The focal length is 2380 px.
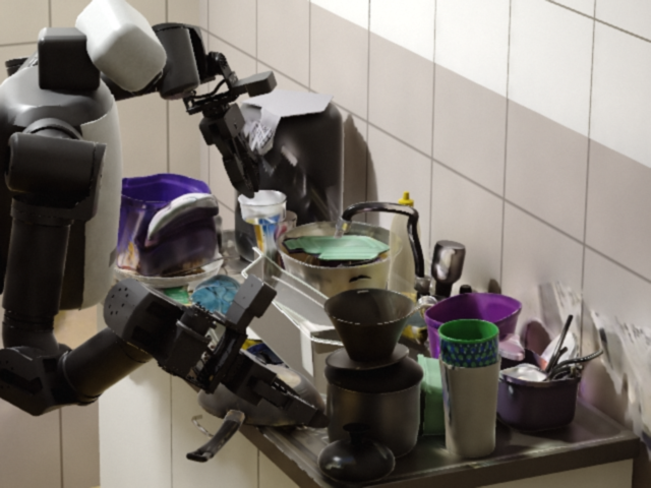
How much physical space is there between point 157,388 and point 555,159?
0.936 metres

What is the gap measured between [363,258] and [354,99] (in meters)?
0.411

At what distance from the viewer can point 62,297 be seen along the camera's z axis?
12.040 feet

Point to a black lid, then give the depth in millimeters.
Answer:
(347, 453), 3605 millimeters

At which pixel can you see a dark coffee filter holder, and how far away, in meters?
(359, 329), 3.634 meters

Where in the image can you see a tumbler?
(464, 413)

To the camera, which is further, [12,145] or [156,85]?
[156,85]

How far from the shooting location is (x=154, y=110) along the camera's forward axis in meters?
5.329

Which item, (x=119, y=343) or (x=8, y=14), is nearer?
(x=119, y=343)

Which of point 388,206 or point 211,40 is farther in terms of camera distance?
point 211,40

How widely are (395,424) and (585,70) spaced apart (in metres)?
0.646

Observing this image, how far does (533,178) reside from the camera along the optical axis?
4.006 meters

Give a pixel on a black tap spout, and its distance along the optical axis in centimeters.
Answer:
(420, 270), 414.0 centimeters

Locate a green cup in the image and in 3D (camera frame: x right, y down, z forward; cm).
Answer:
(459, 346), at (20.5, 15.7, 365.8)

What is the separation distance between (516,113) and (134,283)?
0.970 meters

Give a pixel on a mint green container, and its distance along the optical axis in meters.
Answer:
(331, 245), 4.404 meters

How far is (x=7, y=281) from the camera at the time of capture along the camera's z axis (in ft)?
11.466

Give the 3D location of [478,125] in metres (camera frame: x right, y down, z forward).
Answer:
(0.267, -0.207, 4.162)

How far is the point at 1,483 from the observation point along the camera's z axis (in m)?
5.440

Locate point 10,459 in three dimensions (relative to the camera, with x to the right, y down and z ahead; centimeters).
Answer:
(-71.7, 49.0, 543.2)

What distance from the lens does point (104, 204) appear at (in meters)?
3.626

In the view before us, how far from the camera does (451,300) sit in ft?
13.322

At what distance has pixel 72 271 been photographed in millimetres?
3644
